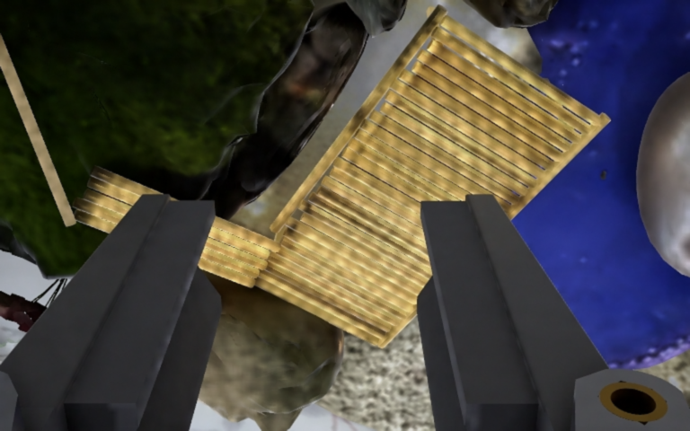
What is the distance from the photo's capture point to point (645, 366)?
0.31 m

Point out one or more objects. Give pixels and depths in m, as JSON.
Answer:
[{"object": "thin tan wooden stick", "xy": [8, 68], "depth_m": 0.196}, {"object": "tan bamboo bridge deck", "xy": [346, 274], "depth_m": 0.241}]

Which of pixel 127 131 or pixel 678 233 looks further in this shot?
pixel 678 233

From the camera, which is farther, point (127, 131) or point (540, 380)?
point (127, 131)

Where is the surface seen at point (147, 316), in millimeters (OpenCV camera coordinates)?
(-24, 12, 101)

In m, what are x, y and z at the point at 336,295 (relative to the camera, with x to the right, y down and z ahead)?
(-0.003, 0.025, 0.248)

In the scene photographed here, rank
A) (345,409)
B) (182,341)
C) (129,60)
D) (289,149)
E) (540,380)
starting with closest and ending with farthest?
(540,380), (182,341), (129,60), (289,149), (345,409)

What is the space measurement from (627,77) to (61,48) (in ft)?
0.56

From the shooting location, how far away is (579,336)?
95mm

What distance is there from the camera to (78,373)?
0.09 m

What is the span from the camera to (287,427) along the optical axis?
252 millimetres

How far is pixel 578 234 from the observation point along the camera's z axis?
0.29 meters

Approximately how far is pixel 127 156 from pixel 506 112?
10.0cm

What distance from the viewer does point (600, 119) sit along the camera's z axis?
0.695ft

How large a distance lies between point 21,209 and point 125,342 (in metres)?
0.15

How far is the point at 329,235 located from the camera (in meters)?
0.23

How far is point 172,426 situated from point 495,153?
13.8cm

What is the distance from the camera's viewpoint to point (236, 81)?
20.7 cm
